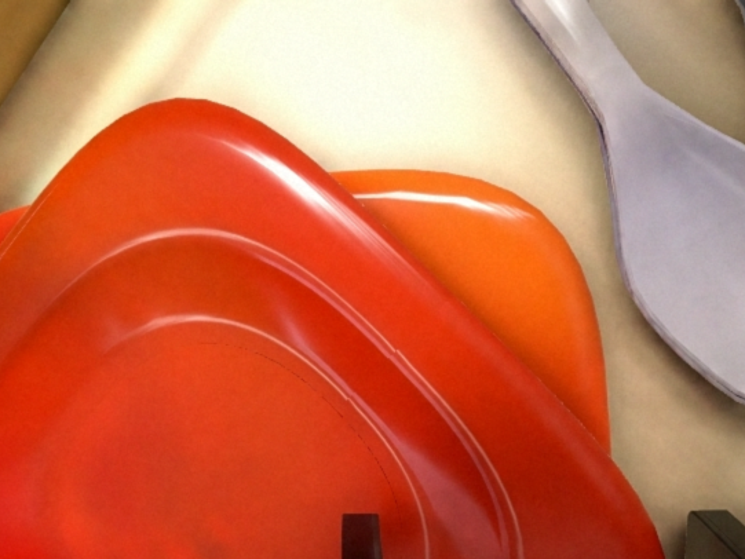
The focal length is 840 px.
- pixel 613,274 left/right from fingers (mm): 16 right
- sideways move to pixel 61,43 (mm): 100 left
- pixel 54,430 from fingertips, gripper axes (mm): 104 left / 14 up / 29 forward
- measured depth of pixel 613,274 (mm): 161
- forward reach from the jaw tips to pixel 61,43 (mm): 36
